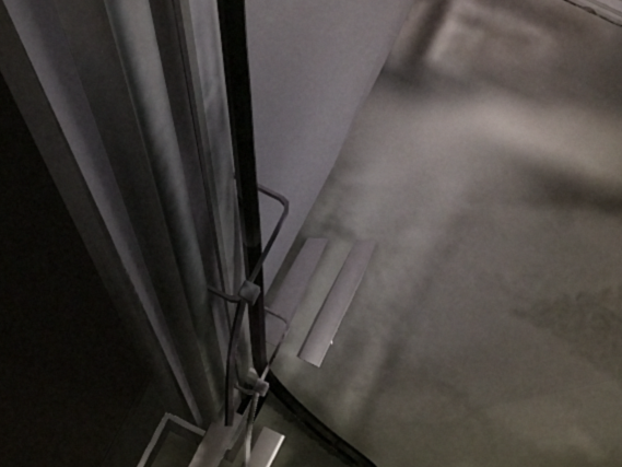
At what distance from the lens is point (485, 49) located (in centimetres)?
65.6

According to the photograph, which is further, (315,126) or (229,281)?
(315,126)

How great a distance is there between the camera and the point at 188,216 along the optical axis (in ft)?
1.134

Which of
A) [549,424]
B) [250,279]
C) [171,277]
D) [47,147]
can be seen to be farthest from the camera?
[549,424]

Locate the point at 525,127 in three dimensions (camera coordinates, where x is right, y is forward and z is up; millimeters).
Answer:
(91, 647, 45)

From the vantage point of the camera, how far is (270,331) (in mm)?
622

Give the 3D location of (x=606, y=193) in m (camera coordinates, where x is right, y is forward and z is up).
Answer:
(0.124, 0.640, 0.017)

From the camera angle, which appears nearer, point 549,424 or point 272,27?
point 272,27

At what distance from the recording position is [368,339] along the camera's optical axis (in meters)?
0.623

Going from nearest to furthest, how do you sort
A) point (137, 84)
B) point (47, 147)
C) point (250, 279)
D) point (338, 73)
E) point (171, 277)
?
point (137, 84)
point (47, 147)
point (171, 277)
point (250, 279)
point (338, 73)

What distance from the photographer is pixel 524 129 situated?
64.7 centimetres

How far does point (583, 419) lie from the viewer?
61.6cm

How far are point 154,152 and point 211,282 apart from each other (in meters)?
0.148

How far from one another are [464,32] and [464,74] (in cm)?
2.0

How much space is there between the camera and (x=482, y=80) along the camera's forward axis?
65.3 cm

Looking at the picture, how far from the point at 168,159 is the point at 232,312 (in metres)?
0.196

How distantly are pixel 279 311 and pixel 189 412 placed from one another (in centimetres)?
8.0

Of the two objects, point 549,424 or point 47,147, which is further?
point 549,424

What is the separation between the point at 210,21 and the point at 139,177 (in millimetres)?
37

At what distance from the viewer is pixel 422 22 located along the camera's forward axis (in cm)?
65.9

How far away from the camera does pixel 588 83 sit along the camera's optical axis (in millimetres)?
653

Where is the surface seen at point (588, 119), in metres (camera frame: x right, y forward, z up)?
(0.118, 0.649, 0.048)

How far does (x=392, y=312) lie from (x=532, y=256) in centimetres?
6.3
